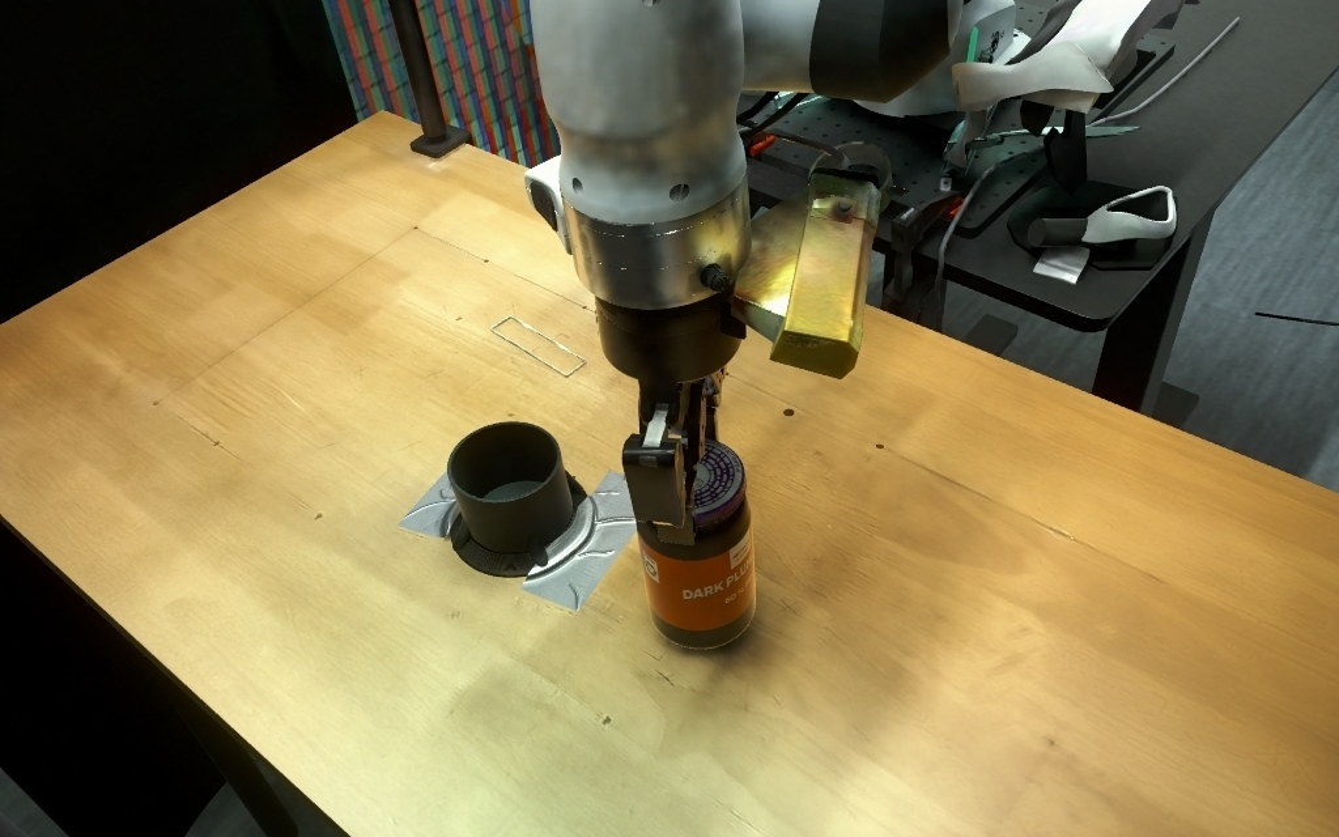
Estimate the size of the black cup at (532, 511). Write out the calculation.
Physical span ≈ 13.6 cm
Edge pixels: (447, 464), (615, 558)
Span in pixels = √((615 − 447)² + (558 − 464)²) = 193 px
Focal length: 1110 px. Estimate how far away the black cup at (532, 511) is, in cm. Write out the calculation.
Distance from the camera = focal length × physical span / span in pixels = 1110 × 13.6 / 193 = 78.2 cm
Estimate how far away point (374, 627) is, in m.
0.763
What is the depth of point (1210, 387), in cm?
208.0
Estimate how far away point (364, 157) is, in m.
1.223
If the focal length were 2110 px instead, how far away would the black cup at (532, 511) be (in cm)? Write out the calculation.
Distance from the camera = focal length × physical span / span in pixels = 2110 × 13.6 / 193 = 148.7 cm
